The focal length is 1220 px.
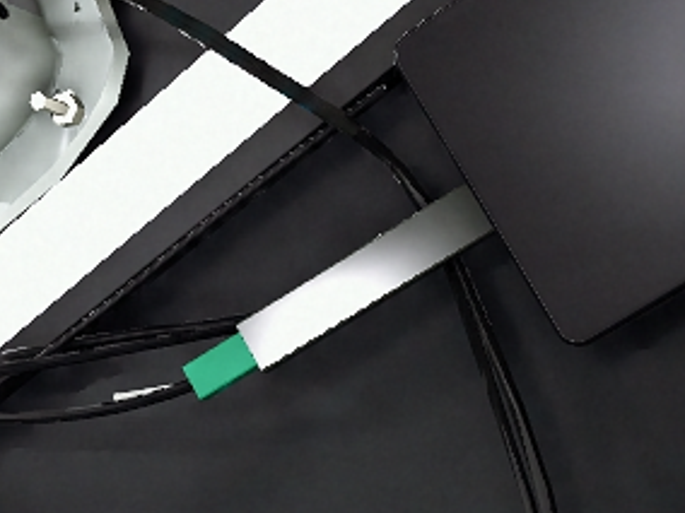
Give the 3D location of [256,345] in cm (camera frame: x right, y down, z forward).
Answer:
(-2.8, 3.0, 40.8)

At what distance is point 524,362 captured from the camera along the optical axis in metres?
0.432

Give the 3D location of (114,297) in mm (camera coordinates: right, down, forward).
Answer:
(-86, 16, 464)

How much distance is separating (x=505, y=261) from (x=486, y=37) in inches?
3.47

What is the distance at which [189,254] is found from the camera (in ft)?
1.576

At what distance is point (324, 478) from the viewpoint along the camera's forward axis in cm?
46.0

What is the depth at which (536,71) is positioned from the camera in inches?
14.89

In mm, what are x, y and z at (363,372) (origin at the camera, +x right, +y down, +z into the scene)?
(8, 43, 454)

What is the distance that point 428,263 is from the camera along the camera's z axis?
401 mm

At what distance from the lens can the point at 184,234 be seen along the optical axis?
1.502ft

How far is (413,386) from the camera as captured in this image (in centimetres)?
44.7

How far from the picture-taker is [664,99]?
14.34 inches

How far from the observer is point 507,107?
1.252 ft
